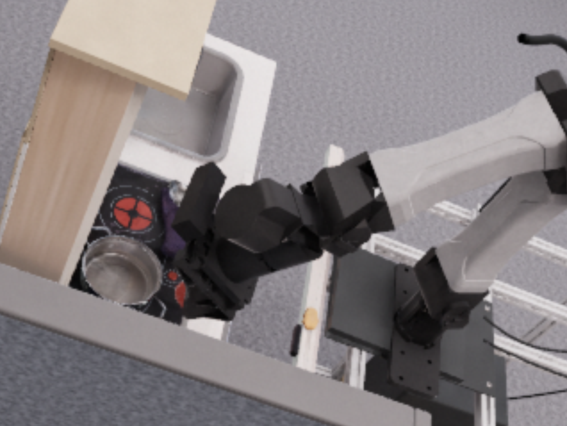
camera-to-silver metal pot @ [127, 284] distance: 1.10 metres
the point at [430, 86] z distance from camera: 2.76 metres
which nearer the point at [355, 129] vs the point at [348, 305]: the point at [348, 305]
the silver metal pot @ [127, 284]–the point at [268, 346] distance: 0.87 metres
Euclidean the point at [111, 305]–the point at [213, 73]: 0.75 metres
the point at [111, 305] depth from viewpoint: 0.76 metres
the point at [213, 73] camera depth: 1.45 metres
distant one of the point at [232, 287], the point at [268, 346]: the point at [268, 346]
